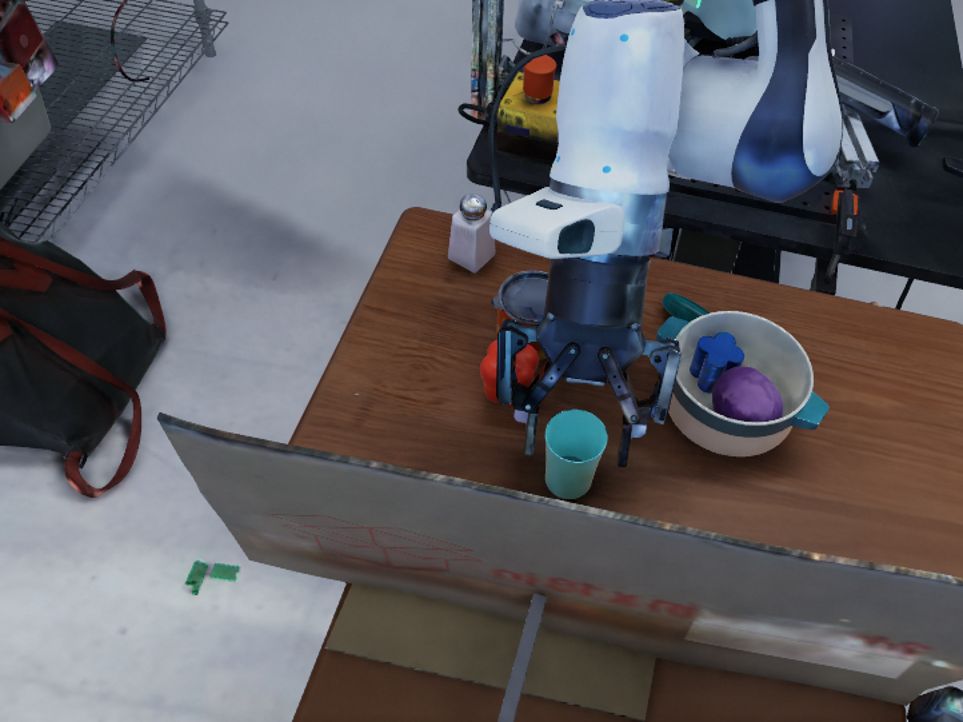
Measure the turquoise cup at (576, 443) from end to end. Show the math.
True span ≈ 7.4 cm
Edge pixels: (576, 409), (576, 497)
Span in the image = 497 - 409 = 88 px
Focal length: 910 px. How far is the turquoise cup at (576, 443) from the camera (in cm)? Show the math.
Distance = focal length · true span / span in the image = 910 · 7.4 / 88 = 76.5 cm
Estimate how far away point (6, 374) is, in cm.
142.9
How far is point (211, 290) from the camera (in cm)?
179.7
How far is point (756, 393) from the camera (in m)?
0.760
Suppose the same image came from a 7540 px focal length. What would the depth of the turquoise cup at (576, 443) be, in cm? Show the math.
Distance = focal length · true span / span in the image = 7540 · 7.4 / 88 = 634.0 cm
